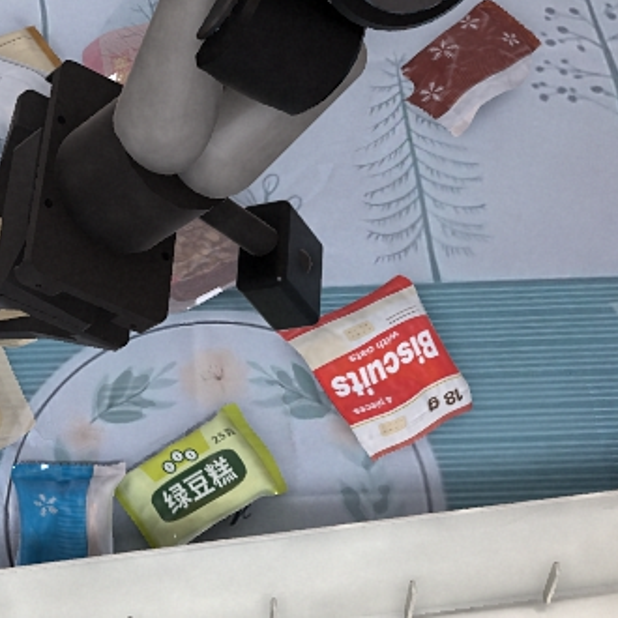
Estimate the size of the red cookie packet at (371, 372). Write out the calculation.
Physical size ≈ 6.3 cm
Endpoints: (328, 396), (438, 337)
Apparent size = √((438 − 328)² + (396 − 337)²) = 125 px
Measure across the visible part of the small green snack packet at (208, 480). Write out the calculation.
Physical size ≈ 7.3 cm
Endpoints: (138, 529), (263, 443)
Apparent size = √((263 − 138)² + (529 − 443)²) = 152 px
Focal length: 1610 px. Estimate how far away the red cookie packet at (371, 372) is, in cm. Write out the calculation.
Distance from the camera = focal length × physical size / apparent size = 1610 × 6.3 / 125 = 81.1 cm
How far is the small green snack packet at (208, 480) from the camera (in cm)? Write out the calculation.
Distance from the camera = focal length × physical size / apparent size = 1610 × 7.3 / 152 = 77.3 cm
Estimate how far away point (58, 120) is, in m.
0.659
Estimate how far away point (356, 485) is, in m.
0.757
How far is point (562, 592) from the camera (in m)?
0.716
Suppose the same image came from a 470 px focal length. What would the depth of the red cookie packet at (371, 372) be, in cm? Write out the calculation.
Distance from the camera = focal length × physical size / apparent size = 470 × 6.3 / 125 = 23.7 cm
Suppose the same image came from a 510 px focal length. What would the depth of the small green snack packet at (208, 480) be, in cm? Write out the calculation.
Distance from the camera = focal length × physical size / apparent size = 510 × 7.3 / 152 = 24.5 cm
